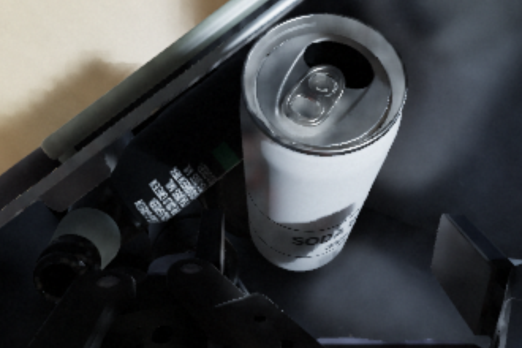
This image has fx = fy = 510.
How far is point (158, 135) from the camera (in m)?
0.291
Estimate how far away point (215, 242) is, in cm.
13.7
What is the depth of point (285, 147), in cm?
16.0
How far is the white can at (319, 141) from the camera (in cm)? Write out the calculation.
True size: about 5.2 cm
Opposite edges: (242, 141), (392, 141)
Size in the image = 392 - 242 = 150 px
Distance from the camera = focal length * true size / size in the image = 510 * 5.2 / 150 = 17.7 cm
